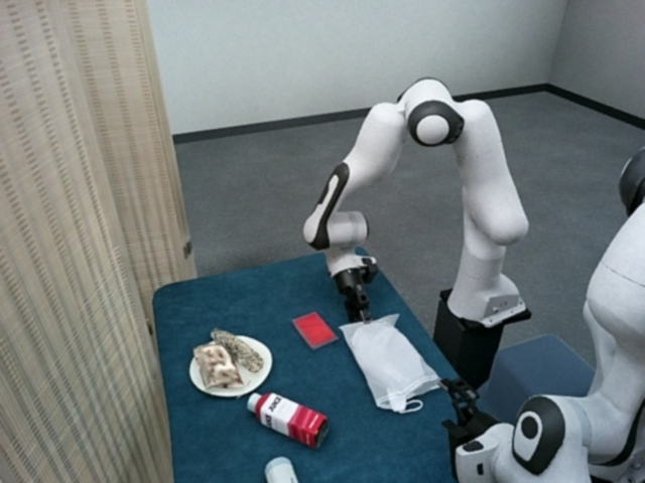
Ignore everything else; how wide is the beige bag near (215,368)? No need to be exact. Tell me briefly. Somewhere near 0.1 m.
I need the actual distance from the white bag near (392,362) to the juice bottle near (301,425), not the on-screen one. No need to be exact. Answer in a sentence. It's about 0.3 m.
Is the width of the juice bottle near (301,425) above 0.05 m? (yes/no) yes
